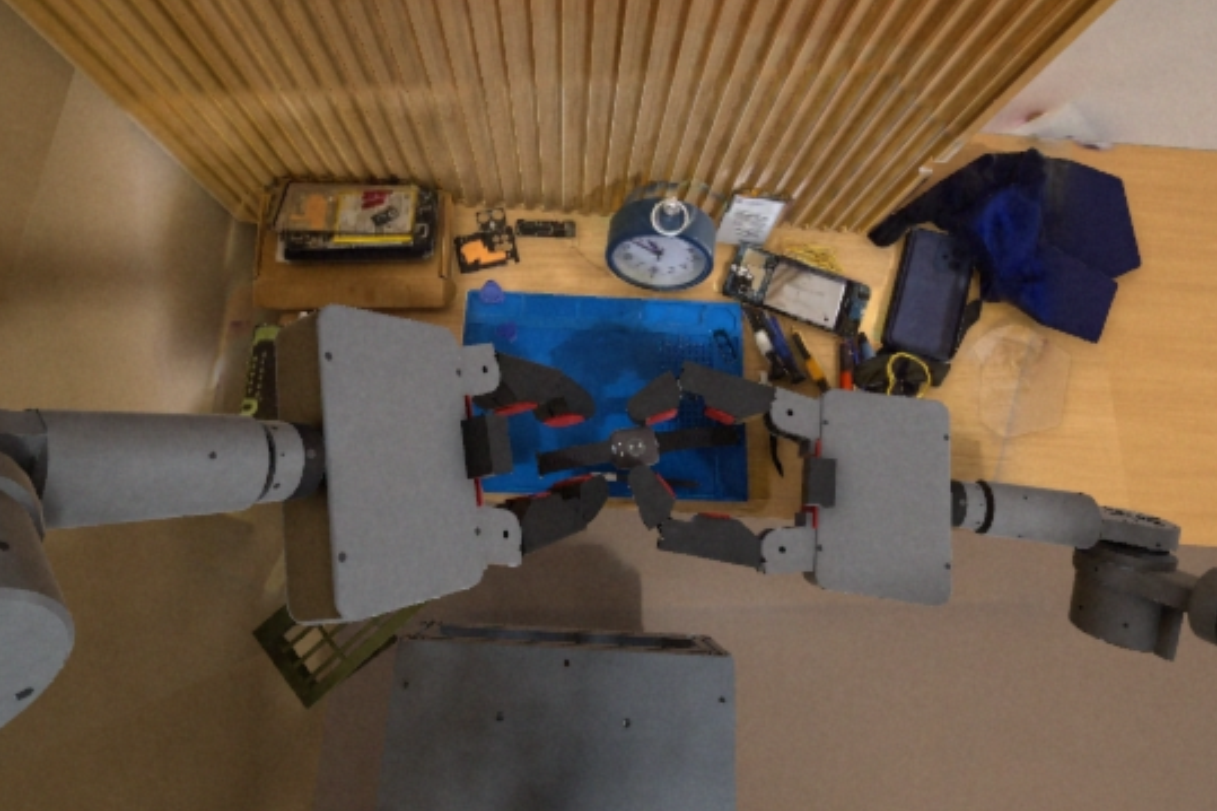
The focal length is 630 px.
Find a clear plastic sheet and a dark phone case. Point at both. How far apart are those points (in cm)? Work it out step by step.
Clear plastic sheet: pixel (1023, 362), depth ≈ 73.3 cm
Dark phone case: pixel (929, 297), depth ≈ 74.6 cm
Offset across the image ≈ 12.9 cm
Depth offset = 74.6 - 73.3 = 1.3 cm
Straight-line distance = √(offset across the image² + depth offset²) = √(12.9² + 1.3²) = 13.0 cm
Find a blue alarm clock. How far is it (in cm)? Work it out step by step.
Pixel: (685, 240)
Edges: (607, 243), (715, 243)
Apparent size = 715 - 607 = 108 px
Real size ≈ 11.1 cm
Distance from the camera = focal length × real size / apparent size = 630 × 11.1 / 108 = 64.8 cm
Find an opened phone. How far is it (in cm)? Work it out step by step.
Pixel: (750, 269)
Edges: (729, 266), (864, 313)
Apparent size = √((864 - 729)² + (313 - 266)²) = 143 px
Real size ≈ 16.5 cm
Distance from the camera = focal length × real size / apparent size = 630 × 16.5 / 143 = 72.7 cm
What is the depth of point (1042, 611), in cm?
138.5
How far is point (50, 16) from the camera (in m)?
0.496
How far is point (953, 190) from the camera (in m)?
0.758
